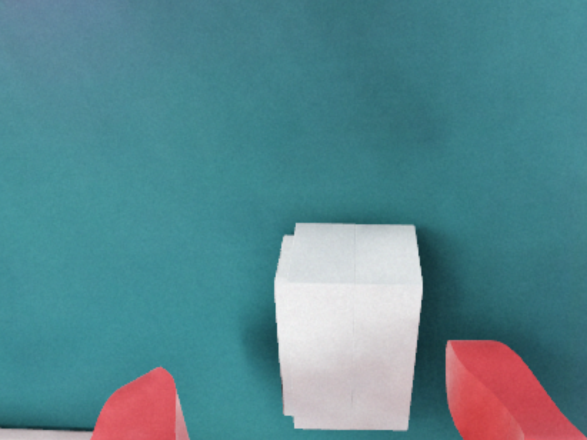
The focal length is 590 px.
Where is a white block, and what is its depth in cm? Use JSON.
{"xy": [357, 352], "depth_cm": 9.0}
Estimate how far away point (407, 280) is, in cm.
8.3
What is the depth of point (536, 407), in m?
0.073
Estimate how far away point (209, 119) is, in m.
0.085
